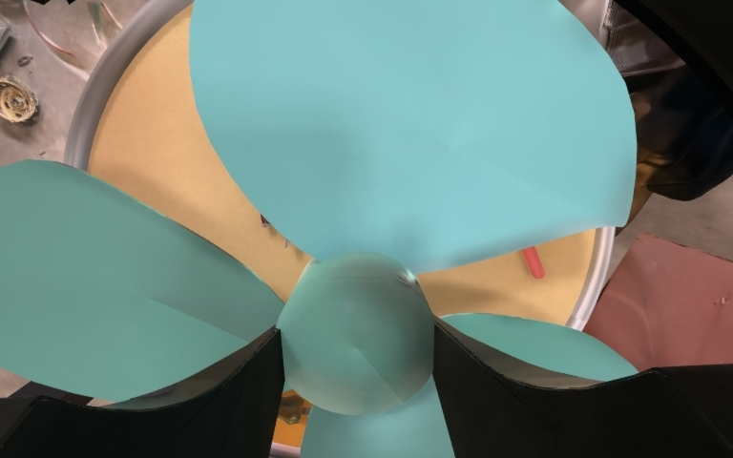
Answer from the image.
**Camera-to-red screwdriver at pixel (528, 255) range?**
203 millimeters

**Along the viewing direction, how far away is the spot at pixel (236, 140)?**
114 millimeters

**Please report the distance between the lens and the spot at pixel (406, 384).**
131 millimeters

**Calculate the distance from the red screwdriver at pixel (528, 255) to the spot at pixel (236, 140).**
197 millimeters

